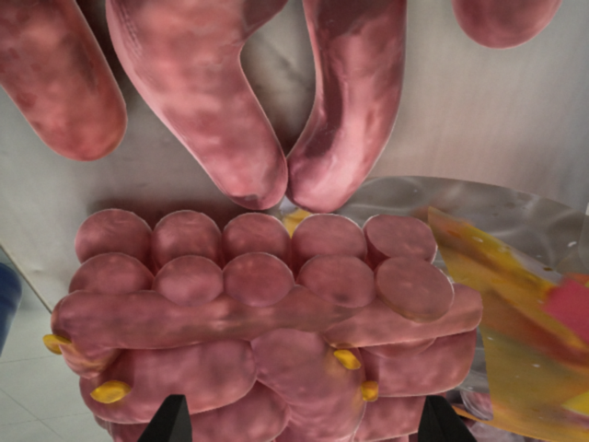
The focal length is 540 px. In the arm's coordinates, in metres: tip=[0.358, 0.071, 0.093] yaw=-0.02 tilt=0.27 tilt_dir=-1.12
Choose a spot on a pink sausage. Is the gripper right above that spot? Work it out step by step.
Pink sausage: at (175, 41)
Going straight down, the gripper lands at: (248, 2)
Gap right in the picture ≈ -0.025 m
Gap up in the picture ≈ 0.006 m (measured parallel to the ground, though from here the point appears below the landing spot)
Picture right, in the arm's axes = (cos(yaw), sin(yaw)) = (cos(-0.02), sin(-0.02)) = (1.000, -0.020)
Picture up, in the arm's axes = (-sin(yaw), cos(yaw)) = (0.020, 1.000)
Move = gap right * picture right + gap up * picture up = -0.025 * (1.000, -0.020) + 0.006 * (0.020, 1.000) = (-0.025, 0.007) m
Goal = tip + move = (0.358, 0.071) + (-0.025, 0.007) = (0.333, 0.078) m
Distance to move = sqrt((-0.025)^2 + 0.007^2) = 0.026 m
Lined up (within 0.02 m)? 0.026 >= 0.02, so no
